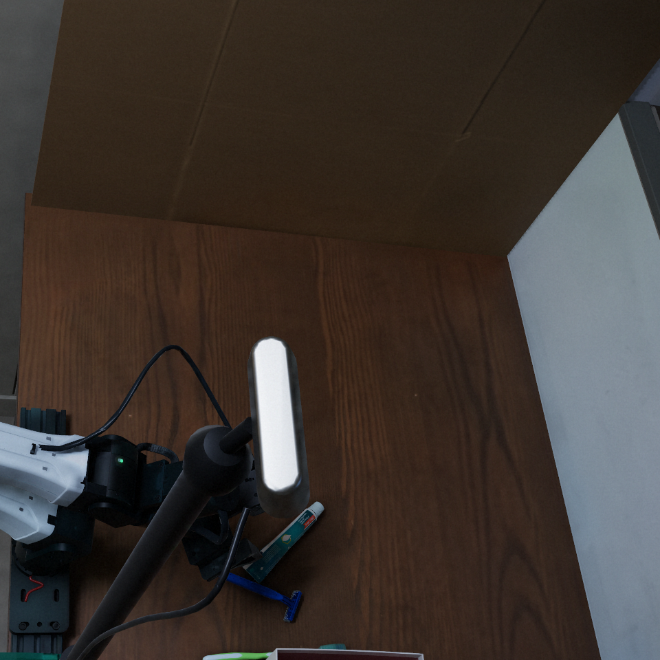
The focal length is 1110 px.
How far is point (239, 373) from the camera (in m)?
1.620
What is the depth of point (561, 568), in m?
1.599
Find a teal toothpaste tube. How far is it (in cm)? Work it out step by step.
Pixel: (300, 524)
Endpoints: (250, 575), (314, 511)
Size in the image = √((314 - 250)² + (575 - 511)²) = 91 px
Actual size ≈ 12.7 cm
Depth = focal length · actual size / size in the image = 1110 · 12.7 / 91 = 154.9 cm
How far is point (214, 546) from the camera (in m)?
1.274
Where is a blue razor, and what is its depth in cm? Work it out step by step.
Pixel: (236, 579)
Endpoints: (235, 584), (296, 606)
Size in the image = √((296 - 235)² + (606 - 584)²) = 65 px
Actual size ≈ 8.4 cm
Depth = focal length · actual size / size in the image = 1110 · 8.4 / 65 = 143.4 cm
